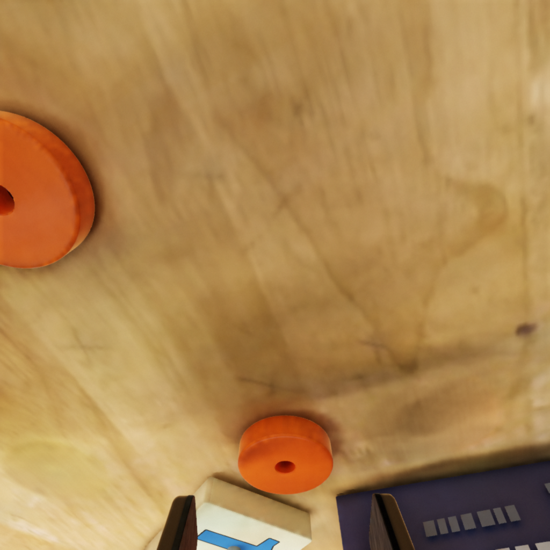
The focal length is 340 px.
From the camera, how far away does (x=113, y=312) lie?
10.8 centimetres

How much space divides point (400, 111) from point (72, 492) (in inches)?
7.75

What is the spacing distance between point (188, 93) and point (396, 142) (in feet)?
0.167

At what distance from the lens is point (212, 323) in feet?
0.359

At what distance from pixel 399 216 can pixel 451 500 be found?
0.121 metres

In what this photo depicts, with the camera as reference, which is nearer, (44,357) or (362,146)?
(362,146)

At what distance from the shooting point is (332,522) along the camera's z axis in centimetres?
16.3

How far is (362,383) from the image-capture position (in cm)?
12.1

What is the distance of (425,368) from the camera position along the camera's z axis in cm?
11.7

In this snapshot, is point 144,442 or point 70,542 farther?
point 70,542

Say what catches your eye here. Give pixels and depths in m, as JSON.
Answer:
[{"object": "orange disc", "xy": [295, 469], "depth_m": 0.129}]

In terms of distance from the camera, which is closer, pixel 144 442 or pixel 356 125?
pixel 356 125

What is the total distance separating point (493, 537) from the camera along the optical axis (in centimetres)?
12.3

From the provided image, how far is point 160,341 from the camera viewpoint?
0.113 metres

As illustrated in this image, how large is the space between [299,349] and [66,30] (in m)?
0.103

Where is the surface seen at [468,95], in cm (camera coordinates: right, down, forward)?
(4.5, -4.1, 7.9)

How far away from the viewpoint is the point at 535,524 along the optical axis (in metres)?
0.123

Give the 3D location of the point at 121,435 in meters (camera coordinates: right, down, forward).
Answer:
(-0.061, 0.064, 0.135)
